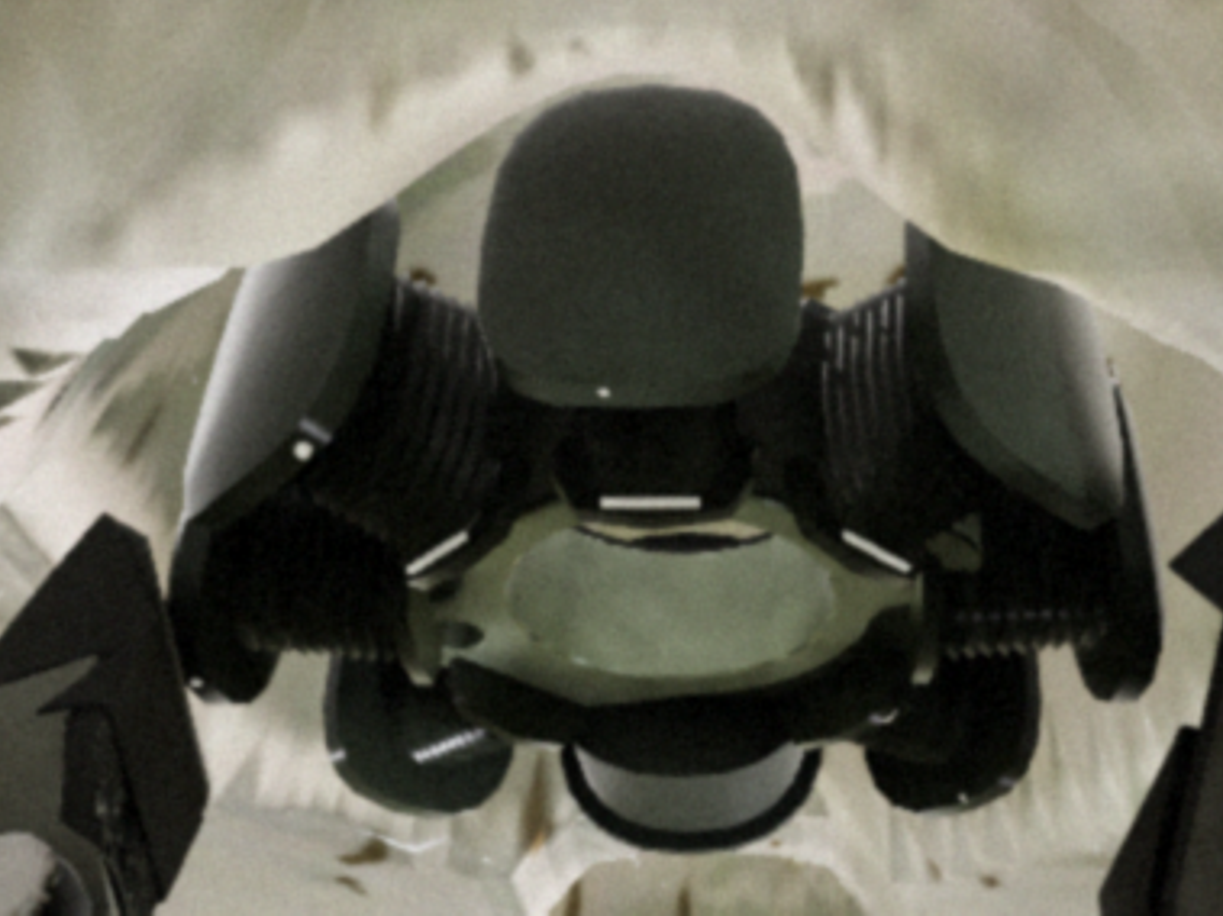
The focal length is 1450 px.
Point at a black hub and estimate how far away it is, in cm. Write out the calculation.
Position in the image: (440, 478)
Opposite edges: (204, 399), (1158, 542)
Apparent span = √((1158 − 204)² + (542 − 399)²) = 965 px
Actual span ≈ 7.5 cm
Distance = focal length × actual span ÷ apparent span = 1450 × 7.5 ÷ 965 = 11.3 cm
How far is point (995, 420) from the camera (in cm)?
9.8
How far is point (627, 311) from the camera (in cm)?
9.3
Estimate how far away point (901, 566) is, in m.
0.113
